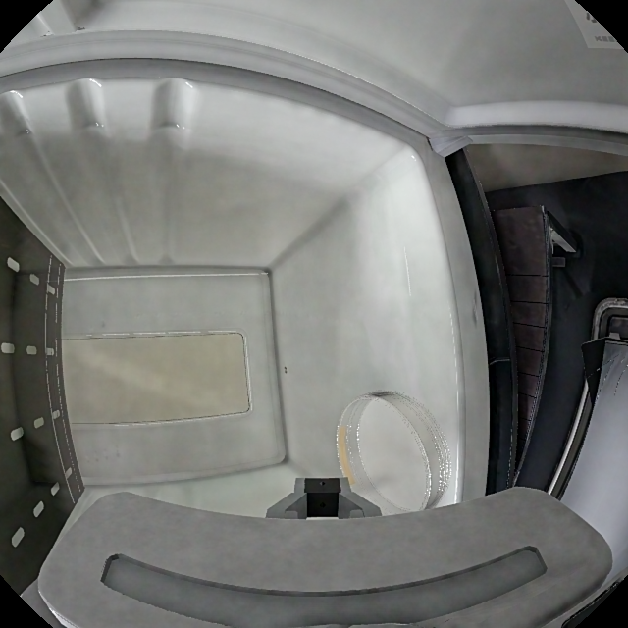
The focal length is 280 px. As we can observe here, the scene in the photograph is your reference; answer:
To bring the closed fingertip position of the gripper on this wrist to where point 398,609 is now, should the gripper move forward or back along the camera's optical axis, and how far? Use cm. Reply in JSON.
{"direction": "back", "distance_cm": 9.5}

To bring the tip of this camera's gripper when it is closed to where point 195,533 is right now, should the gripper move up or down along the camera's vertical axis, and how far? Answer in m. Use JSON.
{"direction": "up", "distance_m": 0.018}

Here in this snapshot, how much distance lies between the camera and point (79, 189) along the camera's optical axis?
0.419 feet

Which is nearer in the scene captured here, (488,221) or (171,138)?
(171,138)

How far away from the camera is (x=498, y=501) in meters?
0.082

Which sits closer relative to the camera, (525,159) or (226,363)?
(525,159)

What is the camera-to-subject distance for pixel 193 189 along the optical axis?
6.56 inches

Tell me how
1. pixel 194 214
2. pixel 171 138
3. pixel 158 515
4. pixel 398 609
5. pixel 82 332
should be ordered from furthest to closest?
pixel 82 332
pixel 194 214
pixel 171 138
pixel 158 515
pixel 398 609

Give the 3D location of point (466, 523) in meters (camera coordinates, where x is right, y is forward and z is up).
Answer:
(0.058, 0.075, -0.079)

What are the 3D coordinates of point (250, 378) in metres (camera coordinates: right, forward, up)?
(-0.079, 0.341, -0.081)

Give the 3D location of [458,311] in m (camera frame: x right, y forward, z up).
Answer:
(0.077, 0.137, 0.001)

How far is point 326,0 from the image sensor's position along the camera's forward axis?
47 millimetres

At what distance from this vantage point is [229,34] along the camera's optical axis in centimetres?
6.1

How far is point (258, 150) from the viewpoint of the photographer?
13.9 centimetres

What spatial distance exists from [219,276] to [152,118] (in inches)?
9.94

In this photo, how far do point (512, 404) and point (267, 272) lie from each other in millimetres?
319

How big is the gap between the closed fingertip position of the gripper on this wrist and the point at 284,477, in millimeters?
187

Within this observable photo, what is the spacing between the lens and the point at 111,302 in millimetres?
272

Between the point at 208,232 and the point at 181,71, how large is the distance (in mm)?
163

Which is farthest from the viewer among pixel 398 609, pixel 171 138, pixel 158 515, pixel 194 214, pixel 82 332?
pixel 82 332

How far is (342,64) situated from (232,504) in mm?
339

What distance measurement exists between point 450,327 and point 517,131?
11.4 cm

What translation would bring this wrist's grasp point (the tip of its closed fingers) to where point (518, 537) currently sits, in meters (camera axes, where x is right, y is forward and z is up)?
(0.069, -0.081, 0.018)

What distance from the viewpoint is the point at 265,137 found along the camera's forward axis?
0.424ft

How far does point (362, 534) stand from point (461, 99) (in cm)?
18.8

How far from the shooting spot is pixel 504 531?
6.4cm
